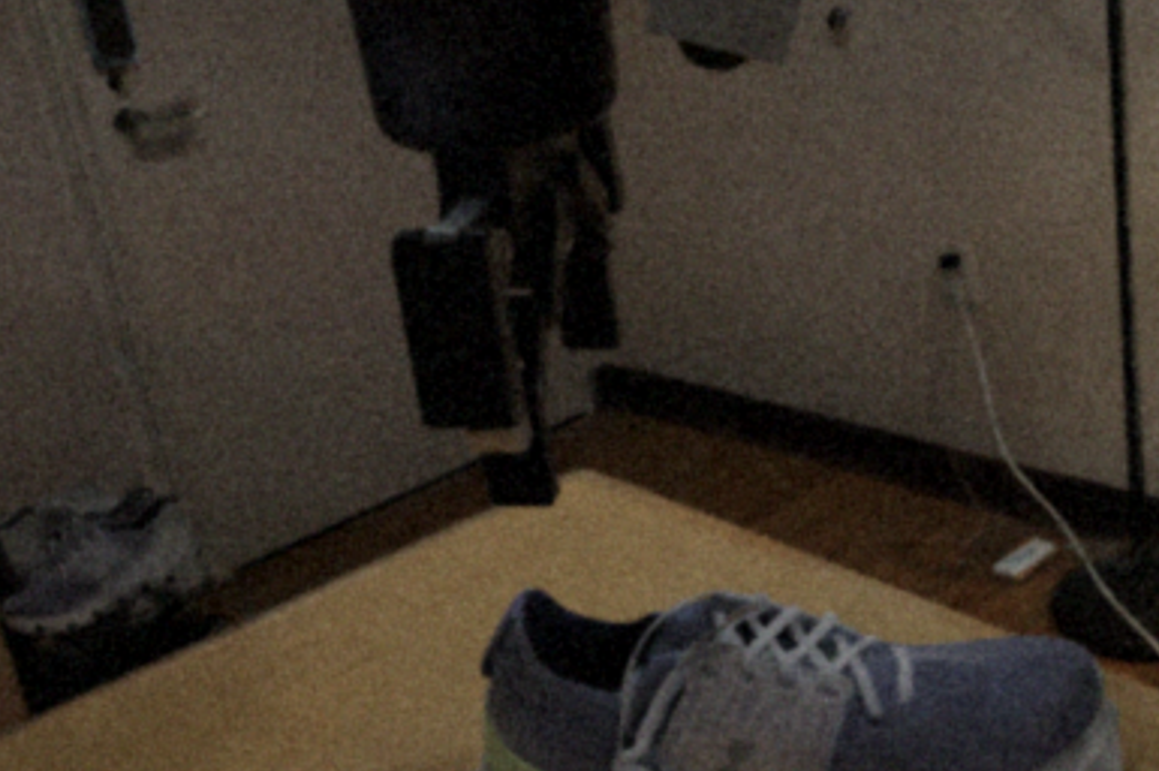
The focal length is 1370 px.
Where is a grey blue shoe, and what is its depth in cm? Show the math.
Pixel: (820, 730)
Edges: (484, 744), (1098, 753)
Apparent size = √((1098 - 484)² + (753 - 744)²) = 614 px
Actual size ≈ 24.2 cm
Depth = focal length · actual size / apparent size = 1370 · 24.2 / 614 = 54.0 cm
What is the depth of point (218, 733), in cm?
71.3
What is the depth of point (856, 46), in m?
2.389
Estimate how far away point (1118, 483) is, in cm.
226.1
